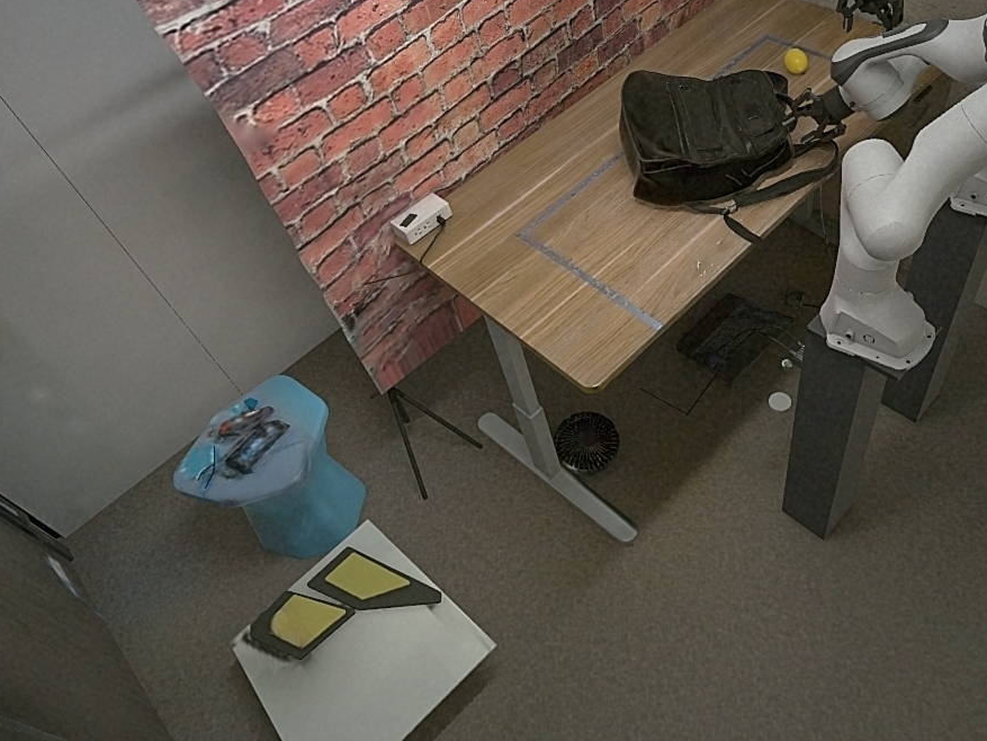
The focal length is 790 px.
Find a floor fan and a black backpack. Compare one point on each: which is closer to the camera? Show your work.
Floor fan: pixel (588, 456), depth ≈ 244.8 cm
Black backpack: pixel (696, 122), depth ≈ 193.5 cm
Comparison: 193.5 < 244.8
Answer: black backpack
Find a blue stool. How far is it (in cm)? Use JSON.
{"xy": [298, 491], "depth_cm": 215.2}
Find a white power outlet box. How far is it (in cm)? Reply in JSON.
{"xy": [436, 211], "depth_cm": 198.2}
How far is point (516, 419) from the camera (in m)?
2.641
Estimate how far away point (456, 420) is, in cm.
267.2
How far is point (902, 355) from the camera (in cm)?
153.6
